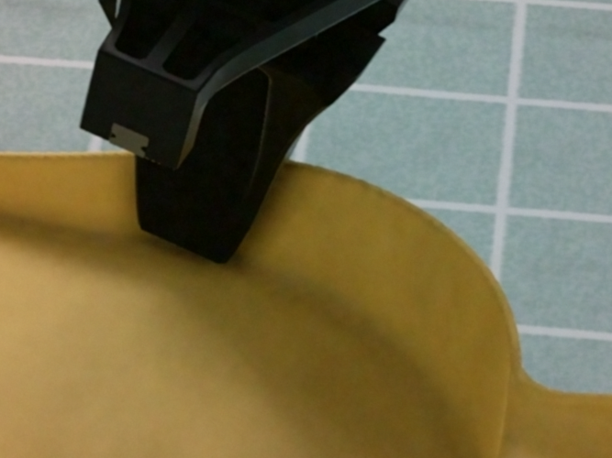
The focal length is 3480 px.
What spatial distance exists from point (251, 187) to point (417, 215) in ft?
0.124

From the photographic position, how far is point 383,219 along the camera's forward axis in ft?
2.297

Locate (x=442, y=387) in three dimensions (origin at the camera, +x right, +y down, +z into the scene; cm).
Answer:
(2.7, 3.2, 69.7)

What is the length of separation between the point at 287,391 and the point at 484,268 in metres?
0.057

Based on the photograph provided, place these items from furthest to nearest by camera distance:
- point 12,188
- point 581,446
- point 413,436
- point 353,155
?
point 353,155 > point 12,188 > point 413,436 > point 581,446

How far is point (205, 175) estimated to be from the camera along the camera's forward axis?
28.06 inches

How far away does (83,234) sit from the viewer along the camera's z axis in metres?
0.741

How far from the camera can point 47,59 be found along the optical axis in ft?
2.718

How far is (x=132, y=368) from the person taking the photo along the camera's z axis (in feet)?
2.325

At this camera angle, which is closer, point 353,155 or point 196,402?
point 196,402

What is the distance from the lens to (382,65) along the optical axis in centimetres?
82.9

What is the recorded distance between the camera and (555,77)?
82.7 cm

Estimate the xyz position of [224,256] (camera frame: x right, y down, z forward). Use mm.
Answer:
(-17, 6, 724)

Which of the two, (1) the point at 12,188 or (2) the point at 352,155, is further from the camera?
(2) the point at 352,155

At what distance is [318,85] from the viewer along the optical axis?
66.9 centimetres

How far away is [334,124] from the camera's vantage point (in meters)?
0.812

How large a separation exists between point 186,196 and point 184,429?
2.05 inches

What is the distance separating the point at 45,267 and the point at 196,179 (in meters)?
0.042

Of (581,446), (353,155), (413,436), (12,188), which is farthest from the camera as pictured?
(353,155)

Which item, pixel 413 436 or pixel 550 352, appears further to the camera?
pixel 550 352

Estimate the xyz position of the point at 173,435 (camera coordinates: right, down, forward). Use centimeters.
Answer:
(-2.6, 4.1, 69.3)
